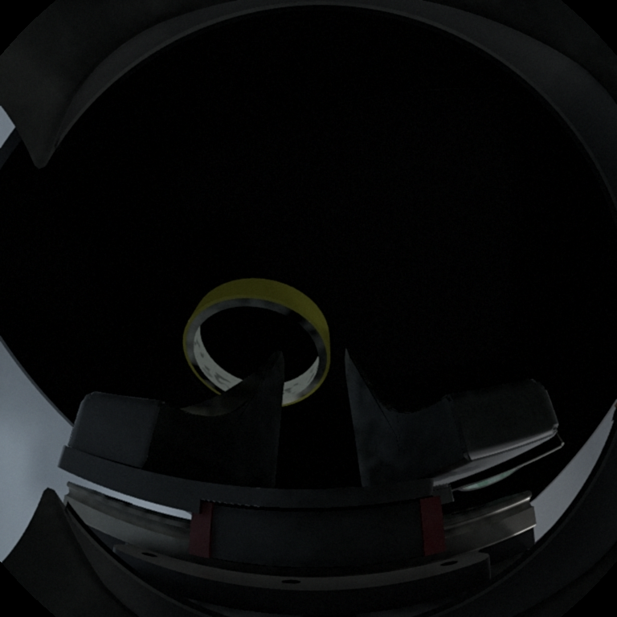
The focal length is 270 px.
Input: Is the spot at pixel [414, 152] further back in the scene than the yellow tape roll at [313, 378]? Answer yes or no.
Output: No.
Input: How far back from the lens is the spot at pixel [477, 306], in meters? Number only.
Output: 0.152
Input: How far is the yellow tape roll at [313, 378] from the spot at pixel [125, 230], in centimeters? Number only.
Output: 13.9
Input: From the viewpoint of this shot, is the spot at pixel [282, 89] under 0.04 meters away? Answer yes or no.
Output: No.
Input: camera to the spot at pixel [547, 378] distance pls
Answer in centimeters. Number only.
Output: 16.1
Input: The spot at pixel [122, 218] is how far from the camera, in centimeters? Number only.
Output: 12.3
